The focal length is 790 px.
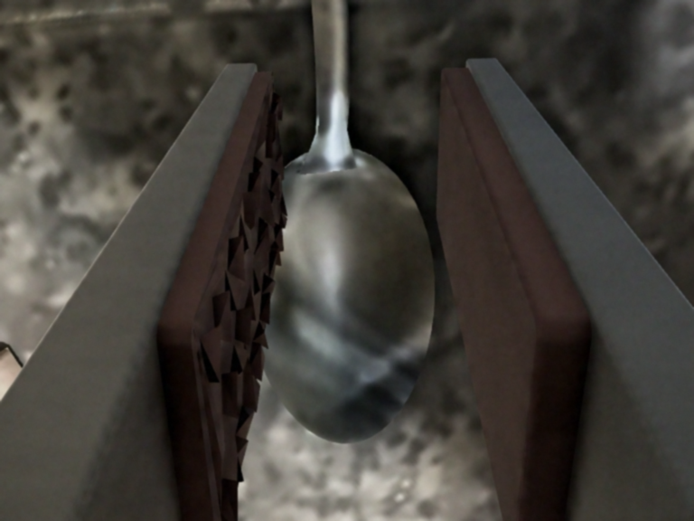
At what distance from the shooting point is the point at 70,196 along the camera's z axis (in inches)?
4.62

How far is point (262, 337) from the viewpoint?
0.07 metres

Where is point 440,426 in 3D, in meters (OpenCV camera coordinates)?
(0.015, 0.026, 0.126)

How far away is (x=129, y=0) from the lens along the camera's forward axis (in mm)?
110

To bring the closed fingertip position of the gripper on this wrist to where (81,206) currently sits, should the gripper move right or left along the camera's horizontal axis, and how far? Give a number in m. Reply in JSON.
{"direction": "left", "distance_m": 0.041}

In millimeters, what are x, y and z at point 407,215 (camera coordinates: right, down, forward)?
(9, -6, 113)

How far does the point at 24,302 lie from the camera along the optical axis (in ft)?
0.40

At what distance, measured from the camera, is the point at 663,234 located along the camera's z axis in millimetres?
119

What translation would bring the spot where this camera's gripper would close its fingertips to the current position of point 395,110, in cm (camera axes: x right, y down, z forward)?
(0.5, -0.8, 1.8)

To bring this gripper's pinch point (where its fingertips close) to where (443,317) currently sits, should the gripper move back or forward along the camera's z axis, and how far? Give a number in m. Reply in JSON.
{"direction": "forward", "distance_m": 0.026}

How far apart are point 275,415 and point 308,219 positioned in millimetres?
33

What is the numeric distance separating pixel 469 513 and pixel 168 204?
9.2 cm

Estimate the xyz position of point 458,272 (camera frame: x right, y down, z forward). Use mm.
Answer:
(11, 1, 78)

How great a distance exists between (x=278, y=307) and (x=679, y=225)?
0.06 meters

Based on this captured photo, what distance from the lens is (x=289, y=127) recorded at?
11.5 cm

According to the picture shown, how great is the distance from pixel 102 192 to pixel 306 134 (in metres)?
0.03

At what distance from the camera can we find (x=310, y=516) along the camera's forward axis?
0.428ft

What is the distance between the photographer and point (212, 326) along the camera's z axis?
50 mm

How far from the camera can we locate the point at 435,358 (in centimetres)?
12.3

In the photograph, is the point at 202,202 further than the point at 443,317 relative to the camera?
No

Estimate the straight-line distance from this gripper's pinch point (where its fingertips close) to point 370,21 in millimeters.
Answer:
25

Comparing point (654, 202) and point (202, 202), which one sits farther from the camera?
point (654, 202)

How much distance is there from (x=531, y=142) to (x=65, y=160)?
7.5cm

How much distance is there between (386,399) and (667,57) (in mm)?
64

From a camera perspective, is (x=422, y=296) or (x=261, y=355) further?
(x=422, y=296)
